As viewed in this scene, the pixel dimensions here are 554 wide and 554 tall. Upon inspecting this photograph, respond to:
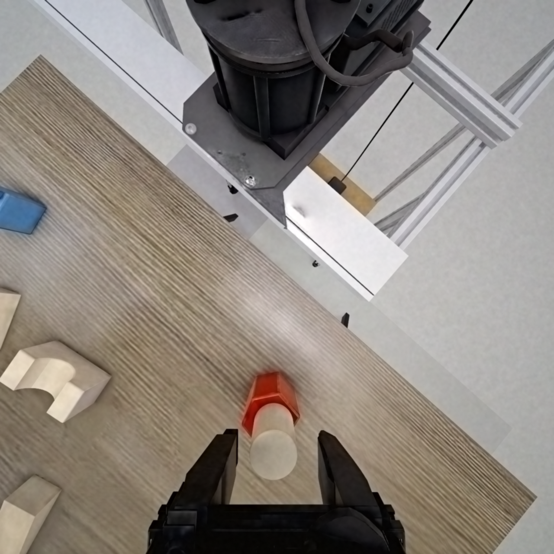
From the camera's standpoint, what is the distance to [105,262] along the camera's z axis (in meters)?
0.198

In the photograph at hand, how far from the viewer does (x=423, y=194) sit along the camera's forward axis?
244 mm

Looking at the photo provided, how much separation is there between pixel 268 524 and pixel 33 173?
0.326 meters

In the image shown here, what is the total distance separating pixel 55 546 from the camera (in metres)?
0.186

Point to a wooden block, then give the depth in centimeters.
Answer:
[80, 380], 17.2 centimeters

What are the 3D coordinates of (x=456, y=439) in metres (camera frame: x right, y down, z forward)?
(0.168, 0.152, 0.195)

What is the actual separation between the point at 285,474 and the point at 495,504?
0.228 m

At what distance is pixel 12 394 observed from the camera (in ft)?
0.627

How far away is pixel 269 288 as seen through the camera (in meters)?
0.199

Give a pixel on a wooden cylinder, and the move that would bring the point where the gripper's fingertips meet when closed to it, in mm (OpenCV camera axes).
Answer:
(272, 463), offset (-3, 3, -5)

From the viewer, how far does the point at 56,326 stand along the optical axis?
19.4 cm

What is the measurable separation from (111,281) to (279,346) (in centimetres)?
17.0

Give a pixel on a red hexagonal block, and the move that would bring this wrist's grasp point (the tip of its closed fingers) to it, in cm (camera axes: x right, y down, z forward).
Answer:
(273, 381), offset (-0.3, -2.0, 4.5)

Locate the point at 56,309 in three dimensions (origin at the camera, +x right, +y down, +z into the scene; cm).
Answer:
(-20.6, 3.0, 19.5)

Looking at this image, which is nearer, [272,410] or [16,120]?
[272,410]

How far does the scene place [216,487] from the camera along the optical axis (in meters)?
0.089

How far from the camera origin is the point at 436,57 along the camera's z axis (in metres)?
0.215

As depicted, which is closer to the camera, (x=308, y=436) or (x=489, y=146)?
(x=308, y=436)

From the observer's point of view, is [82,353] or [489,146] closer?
[82,353]

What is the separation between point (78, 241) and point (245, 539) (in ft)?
0.824
